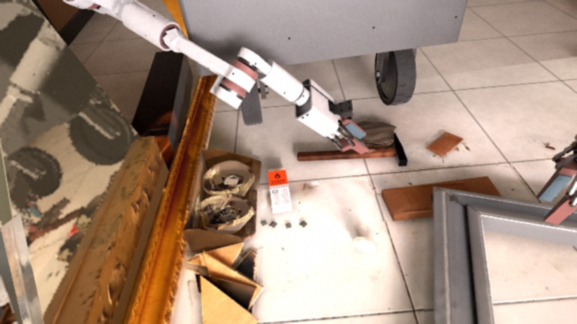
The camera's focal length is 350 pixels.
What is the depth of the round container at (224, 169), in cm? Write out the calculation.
Real size ≈ 10.5 cm
Edge pixels: (203, 178), (254, 178)
Size in pixels = 254 - 203 = 51 px
Distance = focal length · real size / size in pixels = 350 · 10.5 / 51 = 72.1 cm
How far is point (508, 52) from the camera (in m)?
1.122
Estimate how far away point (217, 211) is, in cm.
68.0
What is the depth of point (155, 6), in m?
1.740
